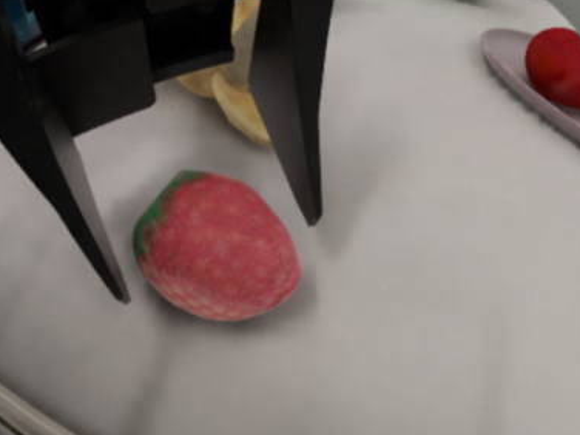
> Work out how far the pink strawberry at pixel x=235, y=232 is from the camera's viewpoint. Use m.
0.114
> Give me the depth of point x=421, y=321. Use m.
0.140
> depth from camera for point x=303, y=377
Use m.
0.126
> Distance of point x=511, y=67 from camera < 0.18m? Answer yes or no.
no
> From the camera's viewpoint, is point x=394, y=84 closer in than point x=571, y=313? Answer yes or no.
no
